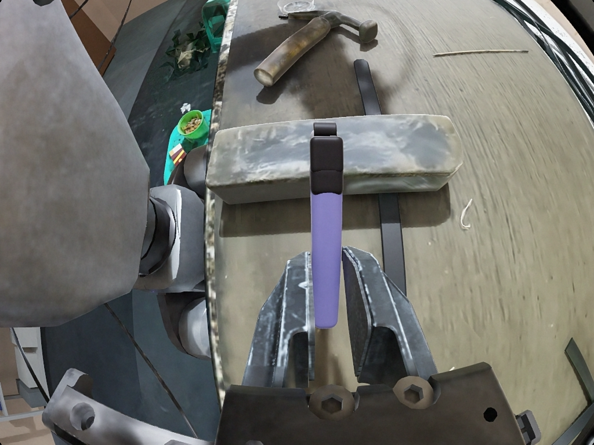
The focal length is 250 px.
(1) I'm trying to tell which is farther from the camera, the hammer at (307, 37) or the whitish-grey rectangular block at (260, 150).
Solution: the hammer
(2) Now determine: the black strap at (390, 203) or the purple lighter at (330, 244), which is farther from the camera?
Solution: the black strap
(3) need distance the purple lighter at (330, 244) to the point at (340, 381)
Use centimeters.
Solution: 12.9 cm
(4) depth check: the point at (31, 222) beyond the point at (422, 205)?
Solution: nope
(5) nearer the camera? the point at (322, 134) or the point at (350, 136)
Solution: the point at (322, 134)
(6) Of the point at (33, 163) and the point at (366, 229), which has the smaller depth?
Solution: the point at (33, 163)
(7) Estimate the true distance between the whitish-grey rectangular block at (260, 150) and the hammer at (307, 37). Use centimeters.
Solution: 16.8 cm
